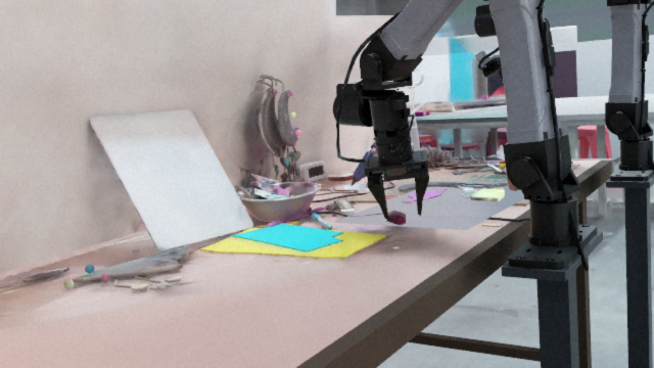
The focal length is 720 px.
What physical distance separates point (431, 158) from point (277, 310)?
105.5 centimetres

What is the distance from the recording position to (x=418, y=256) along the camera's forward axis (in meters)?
1.023

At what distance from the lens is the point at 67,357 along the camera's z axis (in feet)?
2.462

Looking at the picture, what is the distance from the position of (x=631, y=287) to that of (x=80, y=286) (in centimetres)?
111.3

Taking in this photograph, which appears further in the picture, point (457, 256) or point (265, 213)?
point (265, 213)

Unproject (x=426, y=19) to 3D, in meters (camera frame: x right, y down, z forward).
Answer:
(0.144, -0.237, 1.037)

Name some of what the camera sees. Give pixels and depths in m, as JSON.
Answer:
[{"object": "cyan sheet", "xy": [277, 233], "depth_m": 1.218}, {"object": "white board", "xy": [162, 142], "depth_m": 1.258}, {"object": "grey ornament", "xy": [153, 263], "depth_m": 1.067}, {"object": "yellow sheet", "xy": [355, 239], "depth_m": 1.137}]

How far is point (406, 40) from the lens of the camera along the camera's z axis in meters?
1.064

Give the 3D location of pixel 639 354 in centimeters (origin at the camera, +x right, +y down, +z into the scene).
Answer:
(66.6, 36.3, 153.4)

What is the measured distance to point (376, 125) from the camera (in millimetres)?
1134

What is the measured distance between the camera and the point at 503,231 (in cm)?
112.4

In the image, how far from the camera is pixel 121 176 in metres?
1.143

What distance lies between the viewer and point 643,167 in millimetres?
1454

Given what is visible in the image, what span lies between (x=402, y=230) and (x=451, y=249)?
0.159 m

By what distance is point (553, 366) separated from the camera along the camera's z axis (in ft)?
3.250

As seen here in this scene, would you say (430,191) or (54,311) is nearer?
(54,311)

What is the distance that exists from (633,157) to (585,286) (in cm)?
41.3

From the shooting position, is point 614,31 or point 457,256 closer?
point 457,256
